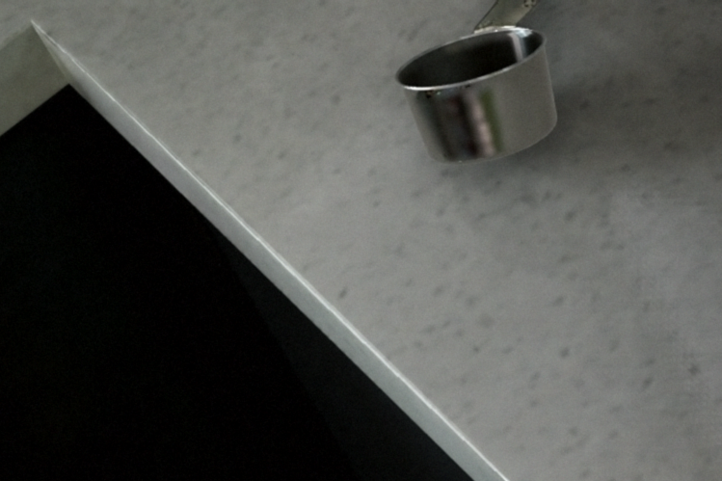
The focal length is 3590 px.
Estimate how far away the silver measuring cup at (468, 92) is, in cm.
122.9
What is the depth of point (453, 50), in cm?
127.3
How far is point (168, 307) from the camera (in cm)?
155.2
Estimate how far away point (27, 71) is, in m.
1.426
